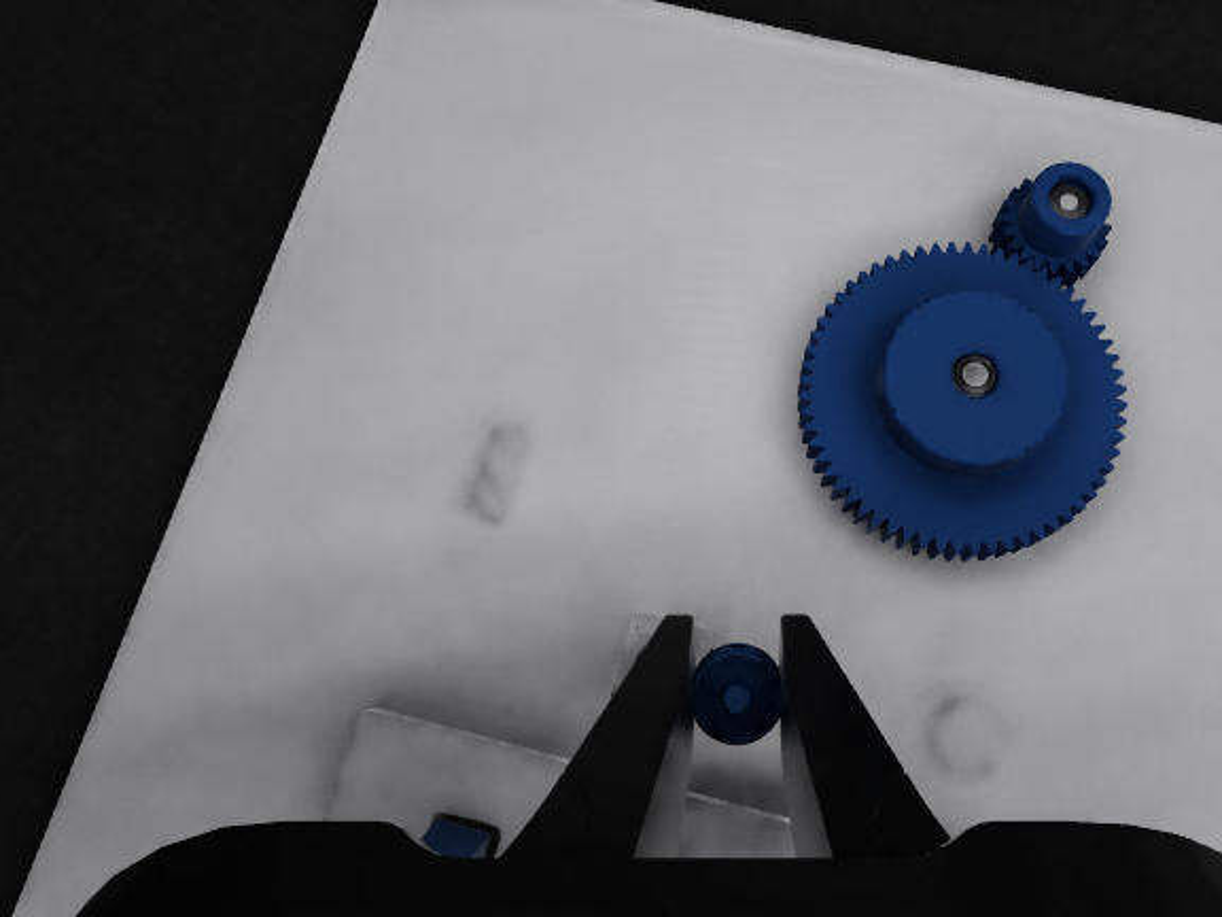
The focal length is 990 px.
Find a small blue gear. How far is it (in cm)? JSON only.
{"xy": [1025, 217], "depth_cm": 19.1}
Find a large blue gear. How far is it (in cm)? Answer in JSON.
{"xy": [1034, 461], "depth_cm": 18.4}
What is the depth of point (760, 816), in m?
0.17
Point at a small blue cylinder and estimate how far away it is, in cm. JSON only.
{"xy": [743, 669], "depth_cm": 14.0}
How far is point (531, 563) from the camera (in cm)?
19.0
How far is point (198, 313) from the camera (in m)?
0.21
